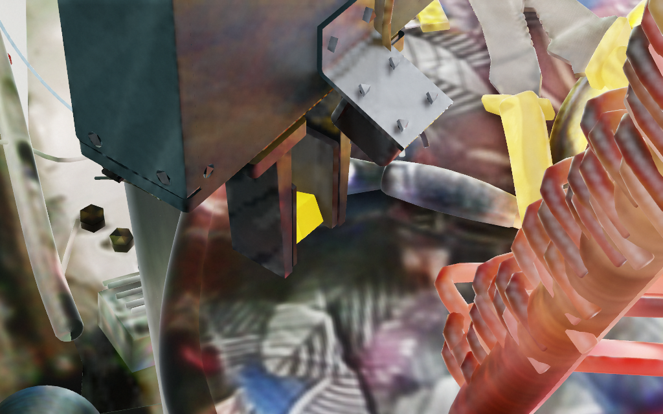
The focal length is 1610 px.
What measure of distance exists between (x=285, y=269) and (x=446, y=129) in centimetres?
12.4

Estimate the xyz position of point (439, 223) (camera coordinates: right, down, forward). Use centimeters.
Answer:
(4.3, 0.6, 63.0)

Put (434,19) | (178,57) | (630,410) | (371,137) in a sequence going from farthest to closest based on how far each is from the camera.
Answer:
(434,19) > (630,410) > (371,137) > (178,57)

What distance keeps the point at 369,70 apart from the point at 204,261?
16.4cm

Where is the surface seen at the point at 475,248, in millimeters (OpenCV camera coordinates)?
(56, 16, 623)

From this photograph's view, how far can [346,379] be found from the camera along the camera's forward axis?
576 mm

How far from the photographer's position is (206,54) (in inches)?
17.13

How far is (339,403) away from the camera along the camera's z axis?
565mm

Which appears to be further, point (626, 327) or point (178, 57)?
point (626, 327)

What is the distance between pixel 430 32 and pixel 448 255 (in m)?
0.12

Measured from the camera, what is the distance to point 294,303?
0.61 meters

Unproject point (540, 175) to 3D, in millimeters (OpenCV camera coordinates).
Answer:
(79, -12, 610)

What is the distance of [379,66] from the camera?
49.9 cm

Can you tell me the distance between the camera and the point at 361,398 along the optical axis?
1.869 feet

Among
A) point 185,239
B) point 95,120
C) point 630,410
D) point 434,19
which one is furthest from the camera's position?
point 434,19

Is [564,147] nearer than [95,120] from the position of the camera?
No

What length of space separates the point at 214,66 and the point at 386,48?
8.0 centimetres

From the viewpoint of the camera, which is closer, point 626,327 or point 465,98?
point 626,327

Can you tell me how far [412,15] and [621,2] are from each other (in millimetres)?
195

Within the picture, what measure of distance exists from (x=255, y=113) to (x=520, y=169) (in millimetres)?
173

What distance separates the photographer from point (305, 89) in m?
0.49

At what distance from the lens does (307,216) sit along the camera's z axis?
572 millimetres

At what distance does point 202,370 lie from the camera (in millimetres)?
588
